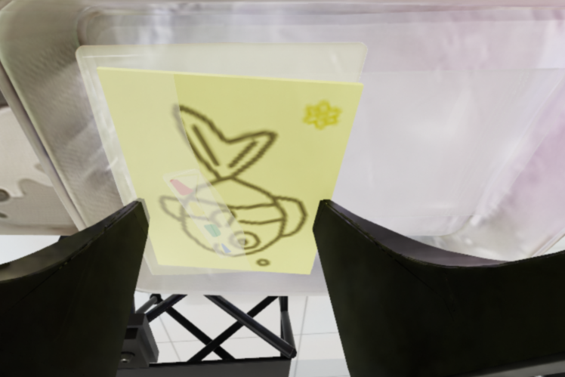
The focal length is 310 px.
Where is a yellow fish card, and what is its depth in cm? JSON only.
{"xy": [267, 127], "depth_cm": 11.2}
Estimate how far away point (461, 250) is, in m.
0.223
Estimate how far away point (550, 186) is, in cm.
16.7
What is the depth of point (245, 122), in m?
0.111
